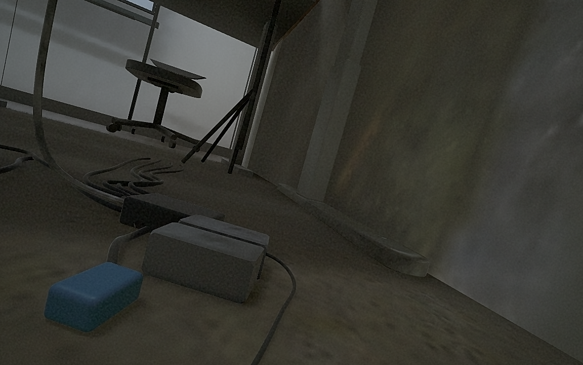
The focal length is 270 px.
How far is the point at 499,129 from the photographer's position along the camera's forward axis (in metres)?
0.349

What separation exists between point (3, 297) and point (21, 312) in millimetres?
17

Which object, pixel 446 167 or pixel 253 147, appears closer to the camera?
pixel 446 167

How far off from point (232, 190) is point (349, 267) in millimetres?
421

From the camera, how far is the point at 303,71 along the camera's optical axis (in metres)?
1.143

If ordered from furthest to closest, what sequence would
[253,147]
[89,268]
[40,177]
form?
[253,147] > [40,177] > [89,268]

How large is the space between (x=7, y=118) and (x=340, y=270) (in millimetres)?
1158

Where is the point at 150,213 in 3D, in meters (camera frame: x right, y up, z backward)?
(-0.135, -0.029, -0.257)

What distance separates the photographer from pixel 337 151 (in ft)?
2.344

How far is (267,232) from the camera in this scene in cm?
37.8

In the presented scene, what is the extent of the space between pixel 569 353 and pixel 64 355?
1.253 ft

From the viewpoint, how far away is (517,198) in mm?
312

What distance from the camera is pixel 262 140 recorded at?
59.34 inches

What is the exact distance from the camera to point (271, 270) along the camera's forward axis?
0.827 ft

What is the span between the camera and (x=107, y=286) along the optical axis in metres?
0.132

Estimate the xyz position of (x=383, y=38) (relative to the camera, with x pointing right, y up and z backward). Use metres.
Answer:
(0.221, 0.345, -0.645)

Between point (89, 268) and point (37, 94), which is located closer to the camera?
point (89, 268)
